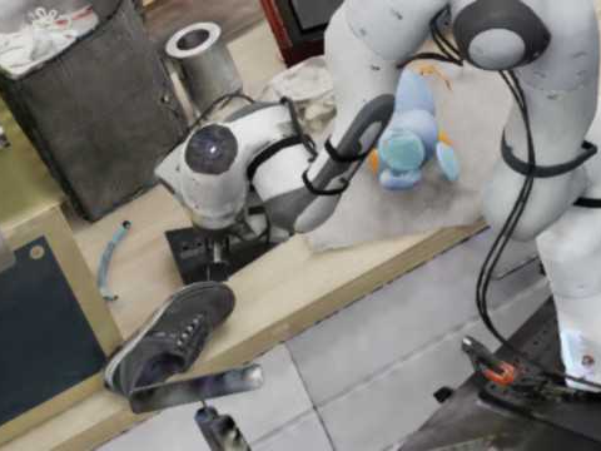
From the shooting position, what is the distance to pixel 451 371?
3.32 meters

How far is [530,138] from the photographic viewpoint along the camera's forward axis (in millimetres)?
2622

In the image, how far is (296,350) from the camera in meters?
3.19

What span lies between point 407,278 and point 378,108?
66.0 centimetres

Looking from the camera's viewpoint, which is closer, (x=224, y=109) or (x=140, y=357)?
(x=140, y=357)

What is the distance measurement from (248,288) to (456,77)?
545 millimetres

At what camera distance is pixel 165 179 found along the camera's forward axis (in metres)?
2.82

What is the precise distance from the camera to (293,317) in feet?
10.36

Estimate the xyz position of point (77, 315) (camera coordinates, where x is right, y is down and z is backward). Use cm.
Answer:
(-33.4, 13.4, -308.8)

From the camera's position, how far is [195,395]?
8.539ft

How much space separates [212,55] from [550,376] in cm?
93.5

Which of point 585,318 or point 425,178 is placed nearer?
point 585,318

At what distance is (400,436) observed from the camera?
10.977 ft

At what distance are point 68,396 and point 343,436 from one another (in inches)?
18.02

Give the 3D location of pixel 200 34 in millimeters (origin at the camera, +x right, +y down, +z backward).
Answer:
(-174, -335, -3617)

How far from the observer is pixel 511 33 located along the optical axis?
8.088ft

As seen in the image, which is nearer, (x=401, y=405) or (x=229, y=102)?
(x=401, y=405)
